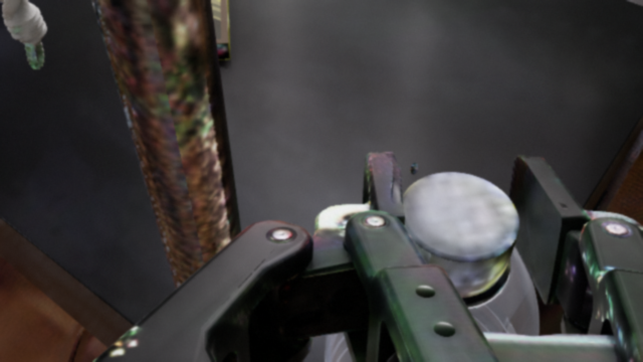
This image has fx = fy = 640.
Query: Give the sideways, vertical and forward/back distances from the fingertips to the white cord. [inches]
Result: 6.8 inches left, 0.6 inches up and 5.5 inches forward in the gripper frame.
